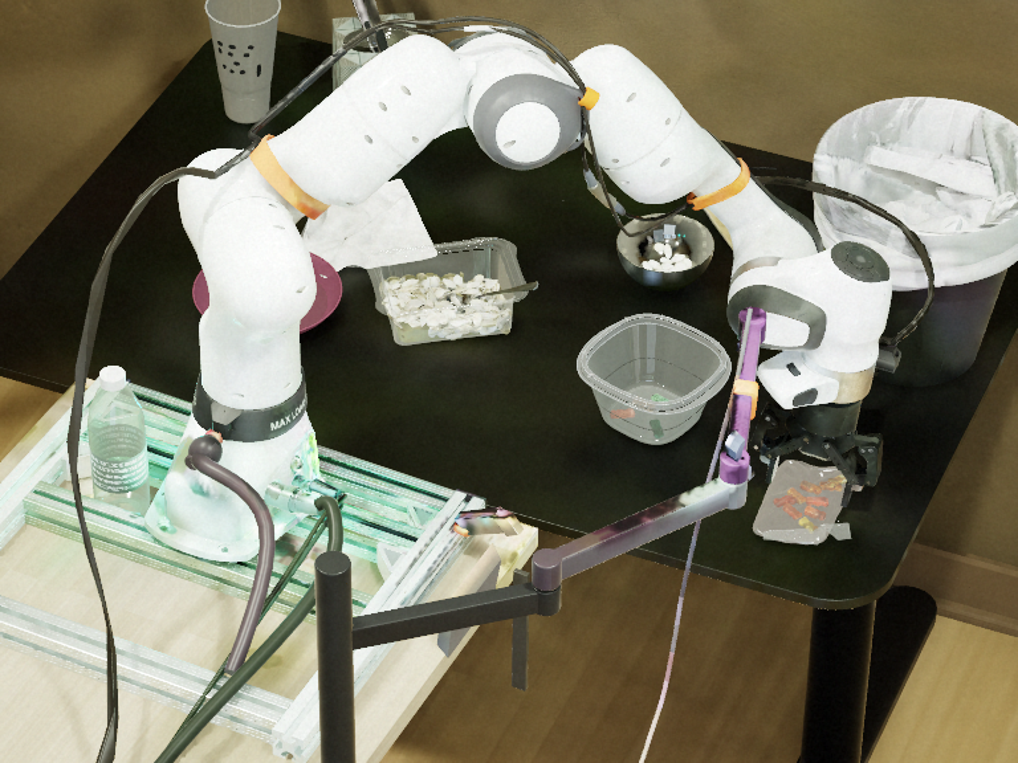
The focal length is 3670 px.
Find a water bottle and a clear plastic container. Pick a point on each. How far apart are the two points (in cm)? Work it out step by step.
Water bottle: at (123, 482), depth ≈ 413.2 cm
Clear plastic container: at (644, 371), depth ≈ 446.5 cm
Difference across the image ≈ 61.2 cm
Depth difference = 446.5 - 413.2 = 33.3 cm
Distance = √(difference across the image² + depth difference²) = √(61.2² + 33.3²) = 69.7 cm
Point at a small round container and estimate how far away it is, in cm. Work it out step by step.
Location: (689, 229)
Edge pixels: (623, 266), (714, 242)
Apparent size = √((714 - 623)² + (266 - 242)²) = 94 px
Real size ≈ 12.5 cm
Distance from the camera = focal length · real size / apparent size = 3670 · 12.5 / 94 = 488.0 cm
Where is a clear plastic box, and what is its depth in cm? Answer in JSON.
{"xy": [422, 262], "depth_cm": 457.7}
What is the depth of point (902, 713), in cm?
503.0
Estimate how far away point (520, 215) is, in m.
4.735
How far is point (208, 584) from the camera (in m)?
4.098
